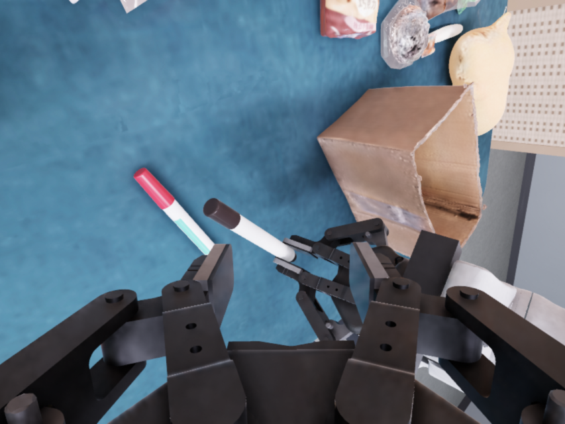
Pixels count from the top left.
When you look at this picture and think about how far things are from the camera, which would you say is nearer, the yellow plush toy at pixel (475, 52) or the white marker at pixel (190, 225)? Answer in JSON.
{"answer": "white marker"}
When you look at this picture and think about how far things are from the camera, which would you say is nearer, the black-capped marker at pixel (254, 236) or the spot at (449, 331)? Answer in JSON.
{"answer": "spot at (449, 331)"}
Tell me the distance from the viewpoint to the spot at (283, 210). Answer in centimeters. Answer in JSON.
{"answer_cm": 49.1}
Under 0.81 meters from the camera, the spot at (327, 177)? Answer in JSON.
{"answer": true}
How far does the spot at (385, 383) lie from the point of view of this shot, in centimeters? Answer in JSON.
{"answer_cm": 6.0}
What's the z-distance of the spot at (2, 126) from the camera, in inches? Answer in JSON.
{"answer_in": 10.9}
